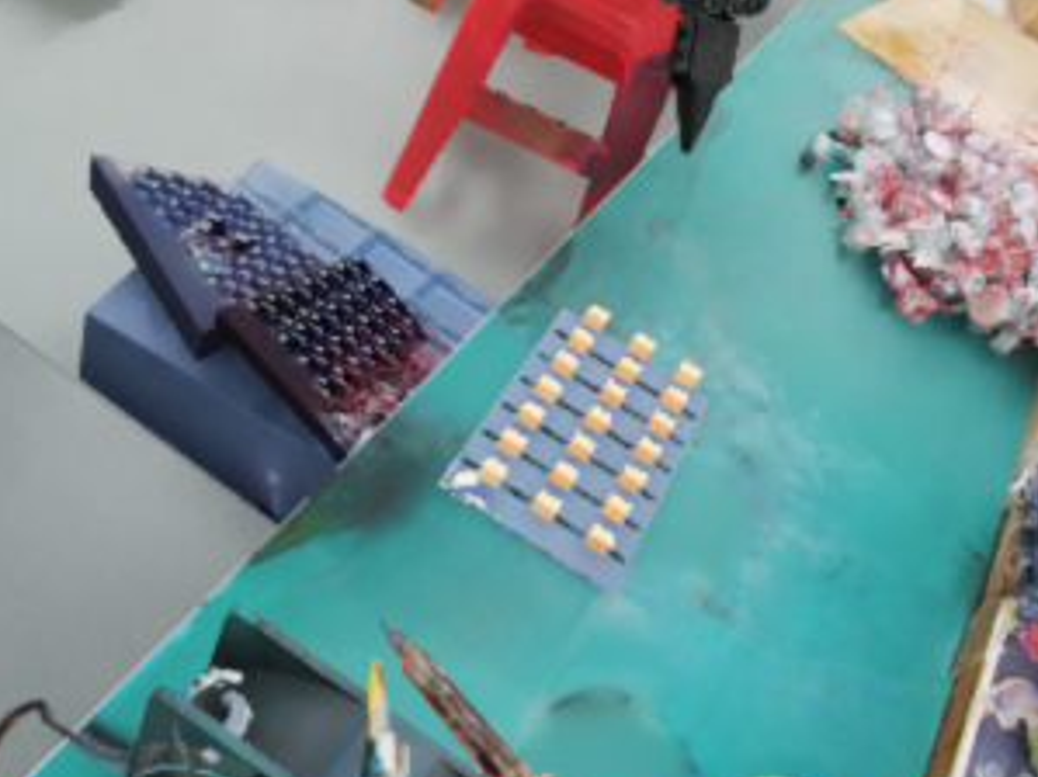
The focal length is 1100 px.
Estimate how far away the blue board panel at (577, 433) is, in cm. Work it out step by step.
Actual size ≈ 9.6 cm
Edge pixels: (506, 388), (665, 489)
Size in pixels = √((665 − 506)² + (489 − 388)²) = 188 px
Distance from the camera = focal length × actual size ÷ size in pixels = 1100 × 9.6 ÷ 188 = 56.2 cm
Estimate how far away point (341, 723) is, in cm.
29.9
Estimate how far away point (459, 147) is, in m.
1.986
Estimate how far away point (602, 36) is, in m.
1.555
